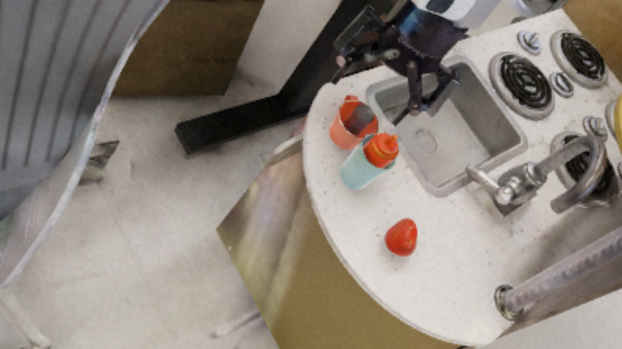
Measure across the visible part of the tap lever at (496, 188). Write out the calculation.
True size ≈ 6.8 cm
Edge pixels: (470, 178), (518, 197)
Apparent size = √((518 - 470)² + (197 - 178)²) = 52 px
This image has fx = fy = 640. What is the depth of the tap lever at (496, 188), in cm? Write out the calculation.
Distance = focal length × true size / apparent size = 640 × 6.8 / 52 = 83.7 cm
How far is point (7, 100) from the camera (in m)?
0.545
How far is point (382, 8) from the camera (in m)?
1.261
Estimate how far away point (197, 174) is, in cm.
133.6
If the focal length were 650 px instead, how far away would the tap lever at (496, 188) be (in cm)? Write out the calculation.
Distance = focal length × true size / apparent size = 650 × 6.8 / 52 = 85.0 cm
